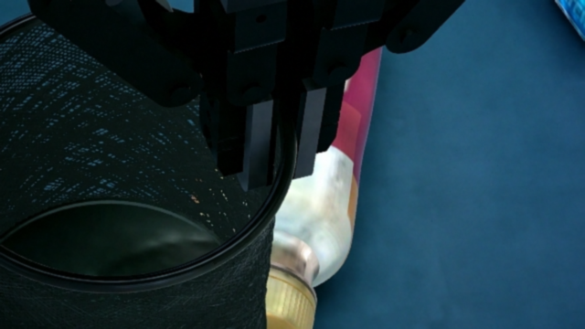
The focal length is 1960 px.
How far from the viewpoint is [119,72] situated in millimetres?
434

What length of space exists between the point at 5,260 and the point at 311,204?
0.20 m

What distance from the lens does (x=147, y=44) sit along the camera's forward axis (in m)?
0.43

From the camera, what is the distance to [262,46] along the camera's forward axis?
17.53 inches

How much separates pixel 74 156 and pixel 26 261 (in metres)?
0.10

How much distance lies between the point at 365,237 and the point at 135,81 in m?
0.27

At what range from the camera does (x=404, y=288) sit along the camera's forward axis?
2.239 ft

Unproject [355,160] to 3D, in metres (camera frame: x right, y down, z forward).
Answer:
(0.021, -0.001, 0.665)

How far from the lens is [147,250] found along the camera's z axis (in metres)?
0.55

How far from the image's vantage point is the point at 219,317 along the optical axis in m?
0.48

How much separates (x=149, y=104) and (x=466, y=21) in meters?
0.26

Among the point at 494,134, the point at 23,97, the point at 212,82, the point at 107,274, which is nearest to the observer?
the point at 212,82

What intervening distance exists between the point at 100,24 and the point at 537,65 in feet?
1.17

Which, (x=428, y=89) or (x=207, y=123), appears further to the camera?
(x=428, y=89)

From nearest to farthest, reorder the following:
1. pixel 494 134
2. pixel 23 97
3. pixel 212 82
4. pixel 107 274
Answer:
1. pixel 212 82
2. pixel 23 97
3. pixel 107 274
4. pixel 494 134

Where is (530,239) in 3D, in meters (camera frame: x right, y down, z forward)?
(0.085, 0.027, 0.699)

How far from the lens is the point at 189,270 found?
1.467ft

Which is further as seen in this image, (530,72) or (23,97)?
(530,72)

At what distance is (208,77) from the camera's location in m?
0.46

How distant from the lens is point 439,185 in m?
0.71

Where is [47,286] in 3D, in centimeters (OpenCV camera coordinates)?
(-5.7, 2.8, 45.2)

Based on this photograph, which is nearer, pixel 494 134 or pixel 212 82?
pixel 212 82

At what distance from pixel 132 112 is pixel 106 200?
40mm
